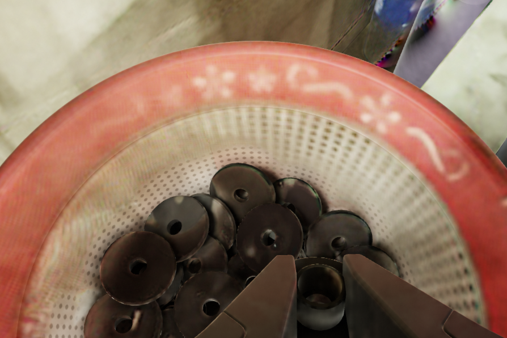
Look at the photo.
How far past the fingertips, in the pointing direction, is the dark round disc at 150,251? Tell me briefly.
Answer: Looks like 7.8 cm.
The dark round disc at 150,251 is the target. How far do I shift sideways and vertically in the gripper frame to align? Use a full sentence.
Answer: It's 6.0 cm to the left and 3.3 cm down in the gripper's frame.
